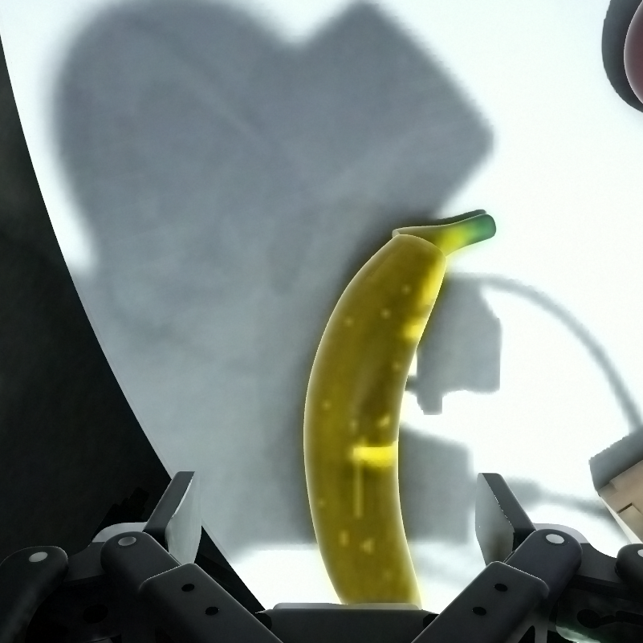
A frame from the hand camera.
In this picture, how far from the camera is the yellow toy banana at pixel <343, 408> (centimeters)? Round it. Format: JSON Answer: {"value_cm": 20}
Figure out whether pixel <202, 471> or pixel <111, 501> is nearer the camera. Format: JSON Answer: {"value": "pixel <202, 471>"}
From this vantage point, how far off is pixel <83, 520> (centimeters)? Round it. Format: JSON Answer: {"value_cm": 108}
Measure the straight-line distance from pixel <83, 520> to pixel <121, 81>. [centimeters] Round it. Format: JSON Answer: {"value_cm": 102}
